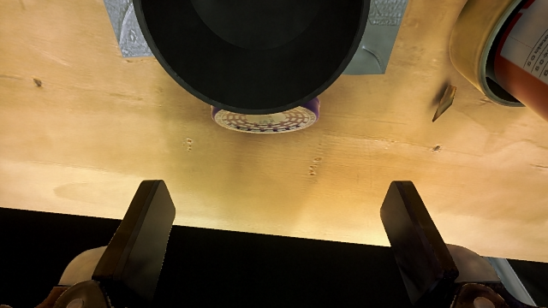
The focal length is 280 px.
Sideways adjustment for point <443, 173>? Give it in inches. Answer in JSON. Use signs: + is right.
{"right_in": 5.8}
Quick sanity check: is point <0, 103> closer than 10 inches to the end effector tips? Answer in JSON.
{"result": true}
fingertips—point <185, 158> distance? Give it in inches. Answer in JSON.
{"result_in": 5.2}
